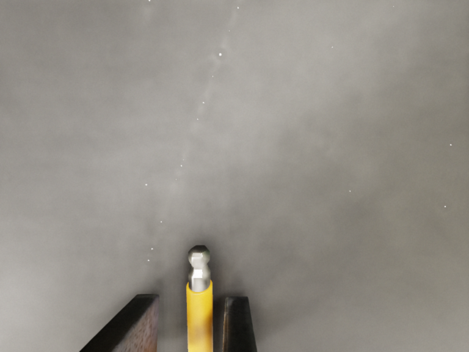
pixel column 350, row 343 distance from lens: 61 millimetres
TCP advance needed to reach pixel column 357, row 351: 6 millimetres
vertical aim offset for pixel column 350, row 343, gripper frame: 8 millimetres down
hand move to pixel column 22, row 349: 61 millimetres to the left, 12 millimetres down, 8 millimetres forward
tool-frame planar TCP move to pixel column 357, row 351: 54 millimetres to the right, 11 millimetres down
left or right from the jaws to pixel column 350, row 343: right
